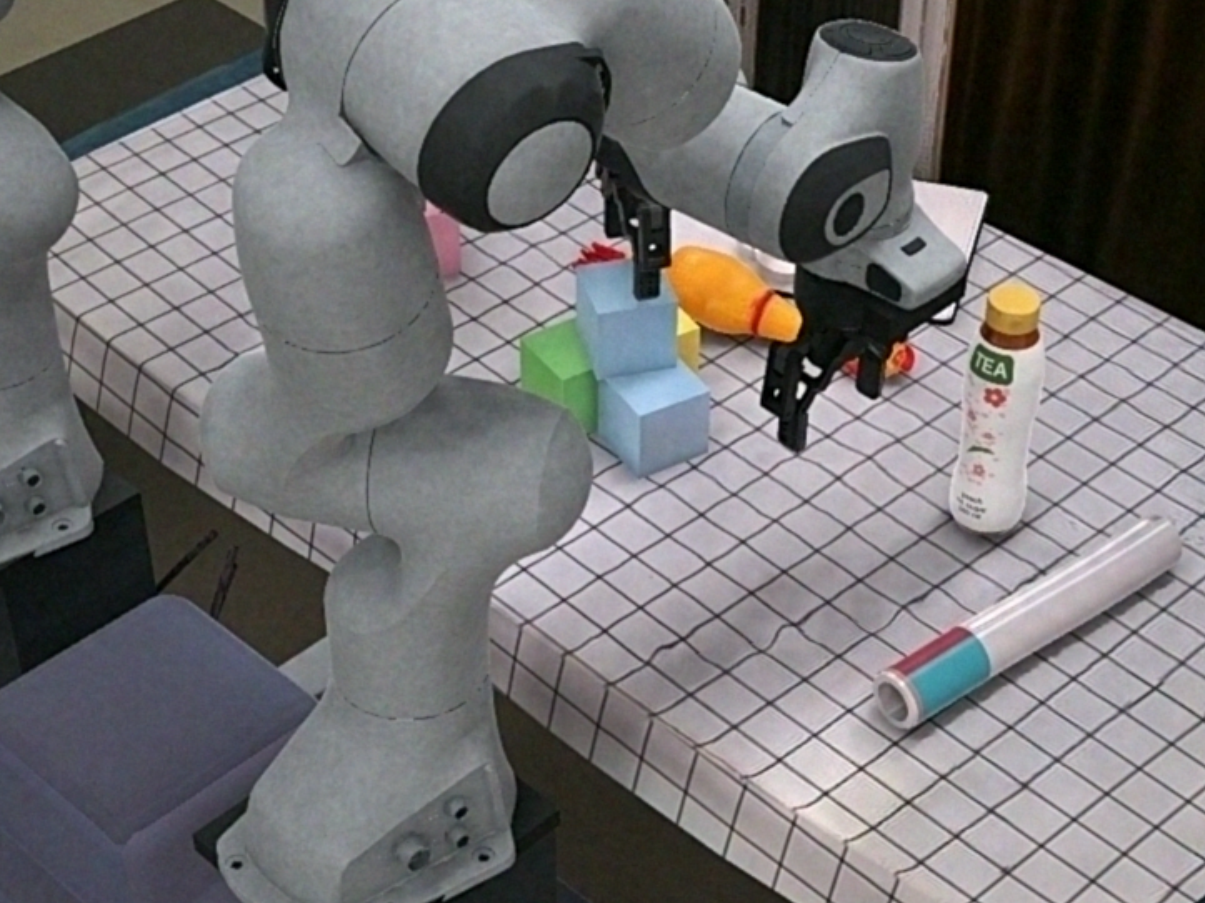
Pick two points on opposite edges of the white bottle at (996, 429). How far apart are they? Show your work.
Physical size ≈ 5.7 cm
Opposite edges: (961, 425), (1031, 434)
Apparent size = √((1031 − 961)² + (434 − 425)²) = 71 px
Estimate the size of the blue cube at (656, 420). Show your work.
Physical size ≈ 8.6 cm
Opposite edges: (642, 373), (670, 468)
Apparent size = √((670 − 642)² + (468 − 373)²) = 99 px
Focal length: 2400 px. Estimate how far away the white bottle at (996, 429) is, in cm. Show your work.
Distance from the camera = focal length × physical size / apparent size = 2400 × 5.7 / 71 = 192.7 cm
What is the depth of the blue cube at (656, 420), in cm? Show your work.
Distance from the camera = focal length × physical size / apparent size = 2400 × 8.6 / 99 = 208.5 cm
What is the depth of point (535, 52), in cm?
123.6
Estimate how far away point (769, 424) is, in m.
2.125
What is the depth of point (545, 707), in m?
1.931
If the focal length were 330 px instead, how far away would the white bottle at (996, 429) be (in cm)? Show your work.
Distance from the camera = focal length × physical size / apparent size = 330 × 5.7 / 71 = 26.5 cm
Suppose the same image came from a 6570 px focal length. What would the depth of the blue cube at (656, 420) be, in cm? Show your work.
Distance from the camera = focal length × physical size / apparent size = 6570 × 8.6 / 99 = 570.7 cm
